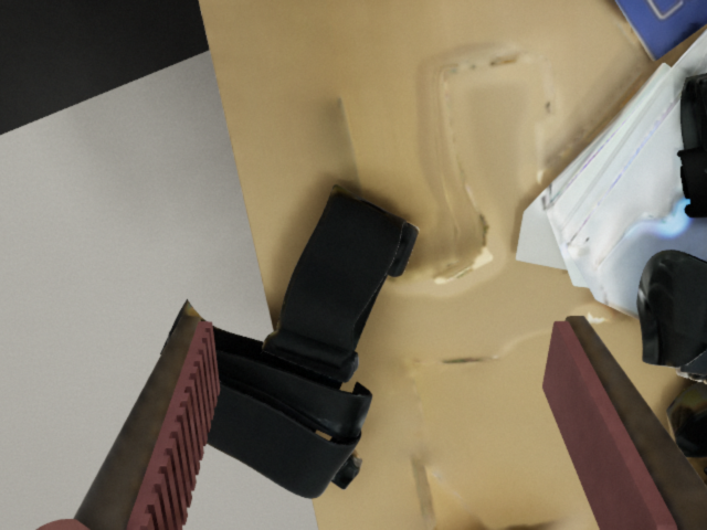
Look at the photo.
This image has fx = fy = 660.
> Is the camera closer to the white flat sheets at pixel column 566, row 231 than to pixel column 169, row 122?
yes
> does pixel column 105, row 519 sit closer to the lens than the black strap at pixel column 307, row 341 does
yes
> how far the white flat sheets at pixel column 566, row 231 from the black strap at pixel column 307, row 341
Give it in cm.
approx. 12.7 cm
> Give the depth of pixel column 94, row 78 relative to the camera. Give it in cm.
approx. 68.9 cm
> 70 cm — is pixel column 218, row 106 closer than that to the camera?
no
